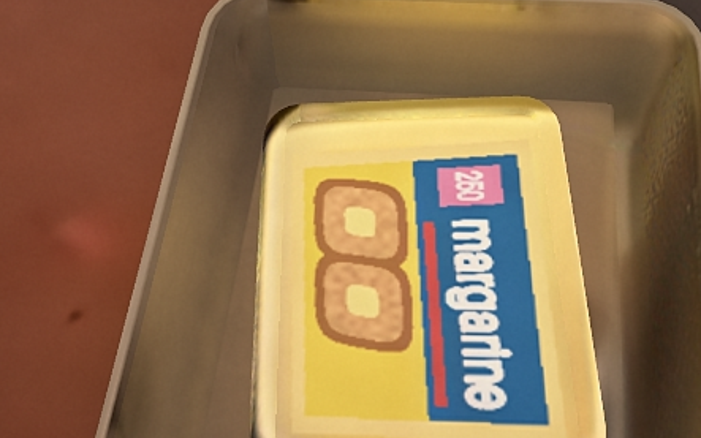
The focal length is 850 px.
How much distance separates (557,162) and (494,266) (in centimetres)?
4.4

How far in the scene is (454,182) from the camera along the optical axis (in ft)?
0.934

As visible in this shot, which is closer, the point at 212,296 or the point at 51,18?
the point at 212,296

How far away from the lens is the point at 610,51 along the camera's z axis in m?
0.345

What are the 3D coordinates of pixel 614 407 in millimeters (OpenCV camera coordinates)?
(93, 66, 303)

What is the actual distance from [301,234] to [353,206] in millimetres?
20

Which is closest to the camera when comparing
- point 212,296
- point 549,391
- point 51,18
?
point 549,391

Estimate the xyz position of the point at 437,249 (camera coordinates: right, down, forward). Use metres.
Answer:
(0.028, 0.010, 0.273)

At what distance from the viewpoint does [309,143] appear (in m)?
0.294

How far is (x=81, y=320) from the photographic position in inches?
12.97

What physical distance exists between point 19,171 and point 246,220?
4.03 inches

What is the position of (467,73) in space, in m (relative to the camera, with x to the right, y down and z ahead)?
(0.050, -0.062, 0.364)

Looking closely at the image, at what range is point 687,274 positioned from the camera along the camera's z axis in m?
0.289

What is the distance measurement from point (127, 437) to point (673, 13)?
0.249m

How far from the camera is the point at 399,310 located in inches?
10.39

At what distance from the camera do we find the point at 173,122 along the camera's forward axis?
36.9 centimetres

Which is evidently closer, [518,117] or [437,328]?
[437,328]

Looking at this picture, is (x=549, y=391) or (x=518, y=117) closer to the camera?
(x=549, y=391)

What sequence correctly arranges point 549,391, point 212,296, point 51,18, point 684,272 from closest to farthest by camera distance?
point 549,391, point 684,272, point 212,296, point 51,18

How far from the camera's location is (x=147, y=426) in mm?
282

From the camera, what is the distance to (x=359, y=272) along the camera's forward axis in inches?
10.64

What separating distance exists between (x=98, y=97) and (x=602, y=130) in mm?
218

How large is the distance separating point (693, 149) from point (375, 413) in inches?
5.82
